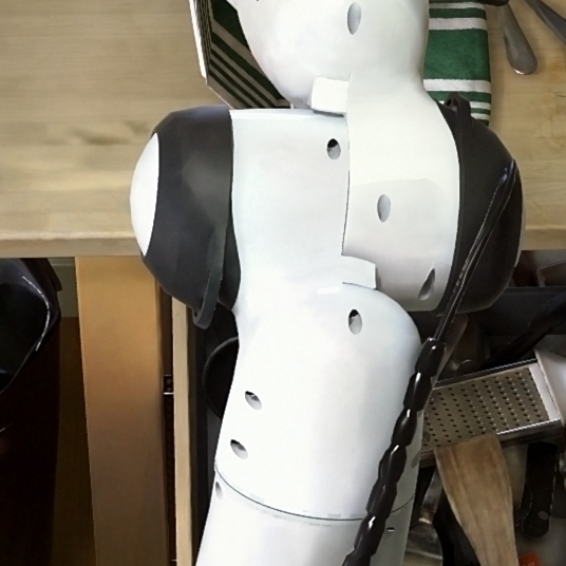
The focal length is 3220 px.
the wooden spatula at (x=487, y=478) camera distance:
238 cm
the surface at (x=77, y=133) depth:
243 cm
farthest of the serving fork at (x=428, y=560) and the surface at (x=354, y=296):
The serving fork at (x=428, y=560)
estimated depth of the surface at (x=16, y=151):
242 cm
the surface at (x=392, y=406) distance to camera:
170 cm
